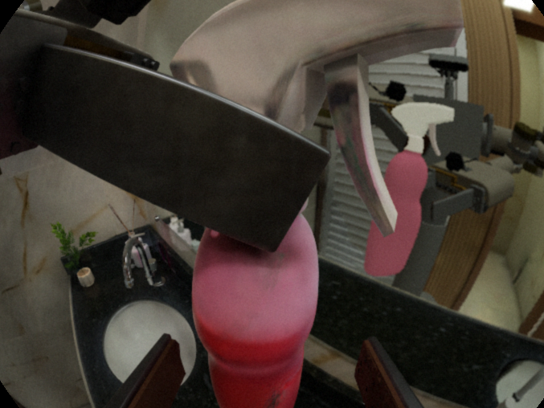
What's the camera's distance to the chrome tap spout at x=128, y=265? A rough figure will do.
0.41 meters

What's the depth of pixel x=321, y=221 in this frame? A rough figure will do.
0.23 meters

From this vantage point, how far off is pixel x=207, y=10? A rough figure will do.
0.27 meters

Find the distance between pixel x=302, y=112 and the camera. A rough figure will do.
0.06 meters

